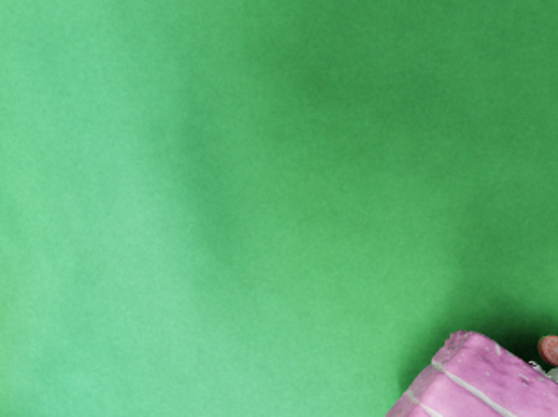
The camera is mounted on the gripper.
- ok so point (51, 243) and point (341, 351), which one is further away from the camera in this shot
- point (51, 243)
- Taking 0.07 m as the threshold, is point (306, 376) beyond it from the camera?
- yes
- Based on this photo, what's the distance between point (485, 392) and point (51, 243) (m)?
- 0.179 m
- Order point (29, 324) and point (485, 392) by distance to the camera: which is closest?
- point (485, 392)
